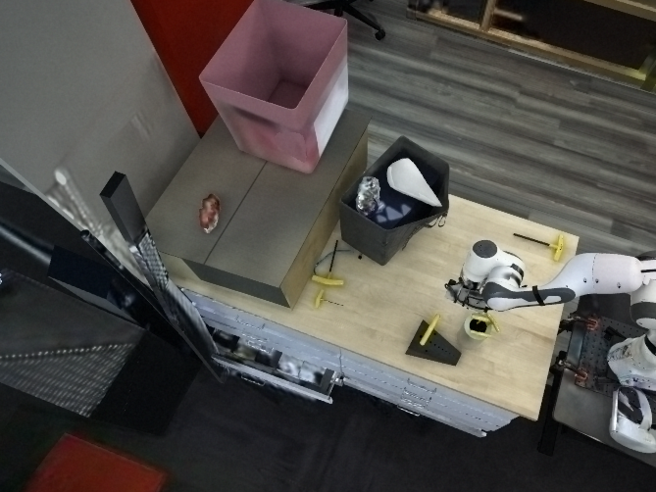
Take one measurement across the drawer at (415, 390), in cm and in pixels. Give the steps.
Real size ≈ 73.6 cm
Opposite edges: (341, 361), (505, 425)
Size in the image = √((505 − 341)² + (425 − 361)²) = 176 px
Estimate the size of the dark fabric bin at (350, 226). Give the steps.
Real size ≈ 50.1 cm
Opposite edges: (353, 247), (441, 158)
Size in the image = √((441 − 353)² + (247 − 158)²) = 125 px
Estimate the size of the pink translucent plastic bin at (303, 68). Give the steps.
Real size ≈ 54.6 cm
Opposite edges: (242, 150), (313, 10)
Size in the image = √((313 − 242)² + (150 − 10)²) = 157 px
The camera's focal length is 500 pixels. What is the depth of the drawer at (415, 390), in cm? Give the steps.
Depth = focal length × real size / size in the image = 500 × 73.6 / 176 = 209.1 cm
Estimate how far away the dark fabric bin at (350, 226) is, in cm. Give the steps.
Depth = focal length × real size / size in the image = 500 × 50.1 / 125 = 200.4 cm
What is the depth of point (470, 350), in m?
1.939
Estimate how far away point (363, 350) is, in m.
1.927
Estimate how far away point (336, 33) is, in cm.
174.1
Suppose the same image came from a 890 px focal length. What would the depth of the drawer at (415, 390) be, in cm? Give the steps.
Depth = focal length × real size / size in the image = 890 × 73.6 / 176 = 372.2 cm
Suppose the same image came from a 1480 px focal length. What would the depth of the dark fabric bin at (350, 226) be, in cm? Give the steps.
Depth = focal length × real size / size in the image = 1480 × 50.1 / 125 = 593.2 cm
